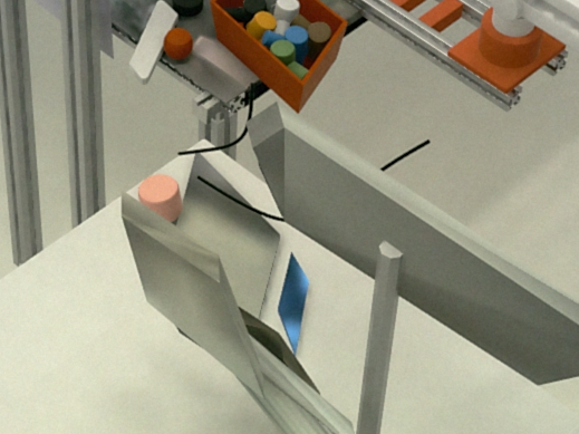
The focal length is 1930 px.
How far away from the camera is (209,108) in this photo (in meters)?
2.67

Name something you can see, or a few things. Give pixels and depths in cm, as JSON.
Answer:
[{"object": "long white block", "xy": [164, 22], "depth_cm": 274.9}, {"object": "short black cylinder", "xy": [185, 1], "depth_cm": 276.9}]

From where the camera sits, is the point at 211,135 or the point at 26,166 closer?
the point at 211,135

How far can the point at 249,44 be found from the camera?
8.740 feet

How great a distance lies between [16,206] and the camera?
3.34m

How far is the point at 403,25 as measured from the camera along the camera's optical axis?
9.032 ft

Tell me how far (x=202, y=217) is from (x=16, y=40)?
2.217ft

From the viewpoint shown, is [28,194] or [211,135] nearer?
[211,135]

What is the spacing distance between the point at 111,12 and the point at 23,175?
56.5 centimetres

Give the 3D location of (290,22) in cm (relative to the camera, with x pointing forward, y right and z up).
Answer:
(268.8, 0.2, 27.1)

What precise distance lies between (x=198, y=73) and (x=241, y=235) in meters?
0.30

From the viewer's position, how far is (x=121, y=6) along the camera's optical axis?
2.79m

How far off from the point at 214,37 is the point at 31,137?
578 millimetres

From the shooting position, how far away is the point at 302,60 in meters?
2.69

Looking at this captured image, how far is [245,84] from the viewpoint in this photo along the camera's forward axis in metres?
2.69

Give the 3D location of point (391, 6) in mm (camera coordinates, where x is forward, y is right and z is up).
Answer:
(2779, 147, 304)

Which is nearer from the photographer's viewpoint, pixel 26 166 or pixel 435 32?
pixel 435 32

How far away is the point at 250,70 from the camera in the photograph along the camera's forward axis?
2.71 m
